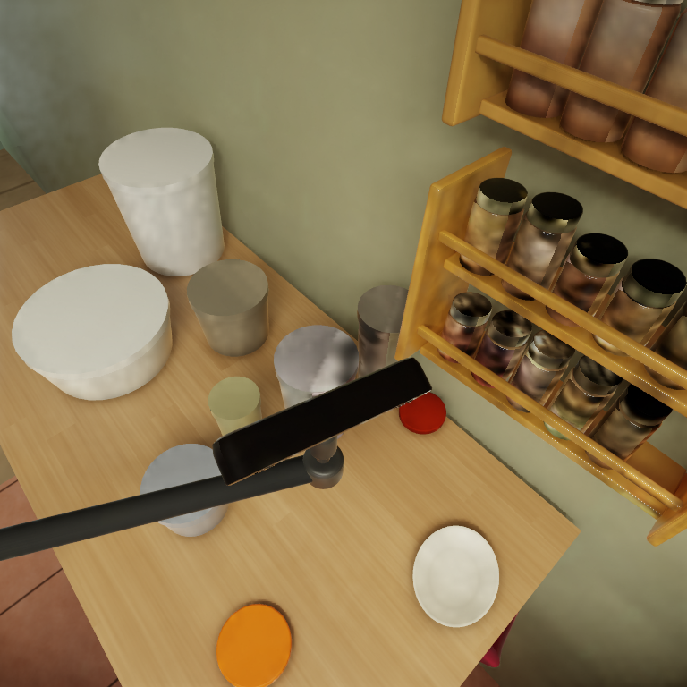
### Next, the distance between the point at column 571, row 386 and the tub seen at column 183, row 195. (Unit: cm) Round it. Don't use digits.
Sixty-five centimetres.

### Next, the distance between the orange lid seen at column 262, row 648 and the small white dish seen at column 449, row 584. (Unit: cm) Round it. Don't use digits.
Twenty-three centimetres.

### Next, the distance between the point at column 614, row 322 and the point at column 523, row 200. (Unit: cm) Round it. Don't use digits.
Twelve centimetres.

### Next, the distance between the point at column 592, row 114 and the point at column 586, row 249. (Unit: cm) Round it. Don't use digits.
Eleven centimetres.

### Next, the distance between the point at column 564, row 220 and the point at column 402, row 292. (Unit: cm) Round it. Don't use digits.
Twenty-nine centimetres.

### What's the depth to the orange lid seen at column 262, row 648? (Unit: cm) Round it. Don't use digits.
Fifty-six centimetres.

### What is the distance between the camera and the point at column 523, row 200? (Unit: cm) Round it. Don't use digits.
Forty-two centimetres.

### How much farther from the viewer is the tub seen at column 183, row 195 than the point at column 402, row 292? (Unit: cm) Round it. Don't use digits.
Fifteen centimetres.

